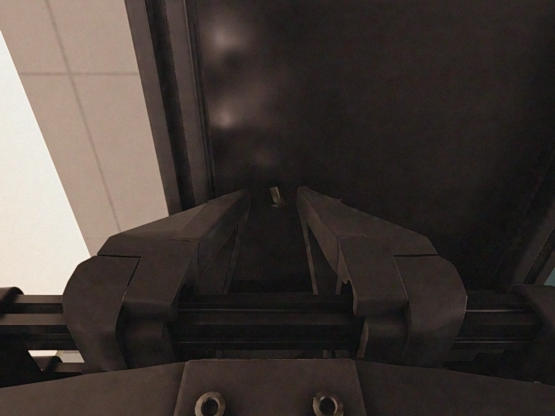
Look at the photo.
Checking: how far is the screw at pixel [273, 190] from my camera right now in meters? Format: JSON
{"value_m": 0.174}
Of the point at [488, 90] and the point at [393, 293], which one is farther from the camera? Format: JSON
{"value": "point at [488, 90]"}
What depth does the camera see the point at [165, 35] at in meters? Format: JSON
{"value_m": 0.126}
Work out which of the point at [468, 340] and the point at [289, 83] is closer to the camera. Format: JSON
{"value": "point at [468, 340]"}
At what distance from the camera does the point at [275, 116] appear in meters? Format: JSON
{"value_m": 0.158}
What distance is the point at [311, 145] from the camera at in meters? Format: JSON
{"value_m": 0.166}
